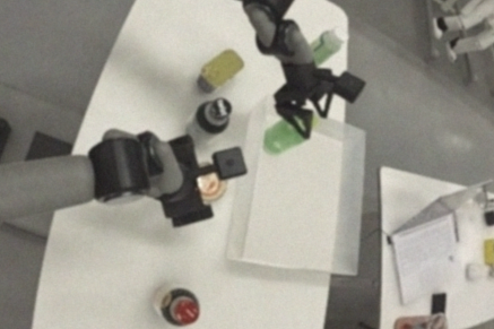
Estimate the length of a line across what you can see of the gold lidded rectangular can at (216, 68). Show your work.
Real span ~ 5.7 cm
Opposite edges: (210, 60), (227, 81)
Span in pixels = sqrt((227 - 210)**2 + (81 - 60)**2) = 27 px
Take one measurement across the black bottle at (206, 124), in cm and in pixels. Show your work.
Real span ~ 6.4 cm
Opposite edges: (193, 111), (218, 136)
Span in pixels = sqrt((218 - 193)**2 + (136 - 111)**2) = 35 px
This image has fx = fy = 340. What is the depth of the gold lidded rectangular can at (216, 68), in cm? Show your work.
Distance from the camera = focal length * real span / span in pixels = 340 * 5.7 / 27 = 71.8 cm
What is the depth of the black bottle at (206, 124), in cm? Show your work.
Distance from the camera = focal length * real span / span in pixels = 340 * 6.4 / 35 = 62.2 cm
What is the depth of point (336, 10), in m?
1.011
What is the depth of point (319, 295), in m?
0.709
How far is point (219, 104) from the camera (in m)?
0.575
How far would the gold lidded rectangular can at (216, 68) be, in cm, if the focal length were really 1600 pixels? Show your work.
Distance from the camera = focal length * real span / span in pixels = 1600 * 5.7 / 27 = 337.8 cm
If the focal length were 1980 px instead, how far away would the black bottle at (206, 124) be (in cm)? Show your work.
Distance from the camera = focal length * real span / span in pixels = 1980 * 6.4 / 35 = 362.1 cm
